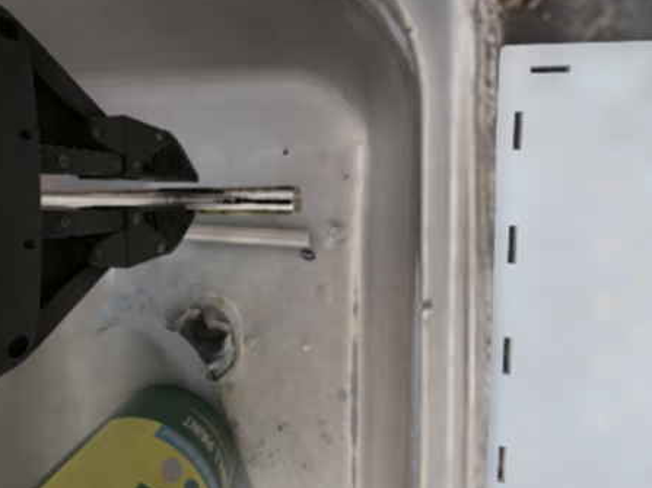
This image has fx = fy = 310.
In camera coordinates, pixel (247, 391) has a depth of 326 mm.
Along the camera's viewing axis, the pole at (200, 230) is 283 mm out.
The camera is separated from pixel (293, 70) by 249 mm.
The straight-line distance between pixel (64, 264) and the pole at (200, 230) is 189 mm.
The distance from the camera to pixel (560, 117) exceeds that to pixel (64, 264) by 45 mm.
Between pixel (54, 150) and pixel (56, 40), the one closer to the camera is pixel (54, 150).
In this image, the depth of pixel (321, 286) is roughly 302 mm.
